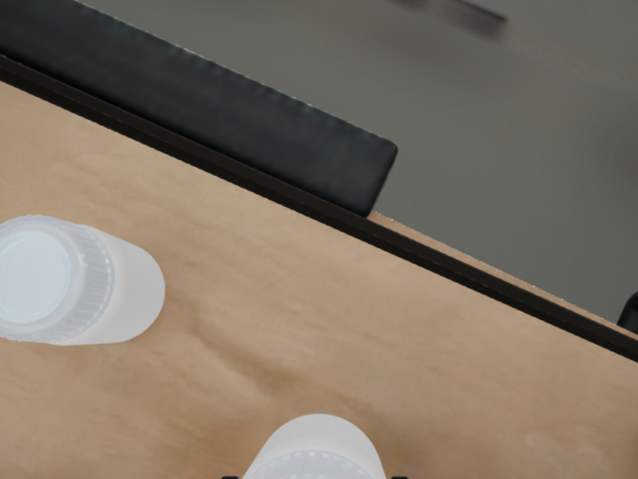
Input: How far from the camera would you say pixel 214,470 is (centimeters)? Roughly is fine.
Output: approximately 19 centimeters
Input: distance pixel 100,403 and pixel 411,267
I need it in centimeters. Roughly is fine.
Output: approximately 12 centimeters
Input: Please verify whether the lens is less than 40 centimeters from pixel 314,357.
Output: yes
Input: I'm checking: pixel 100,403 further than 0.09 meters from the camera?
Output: yes
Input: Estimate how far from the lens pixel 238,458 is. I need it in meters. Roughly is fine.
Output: approximately 0.19 meters
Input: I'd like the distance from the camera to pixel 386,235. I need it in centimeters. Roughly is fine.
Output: approximately 33 centimeters
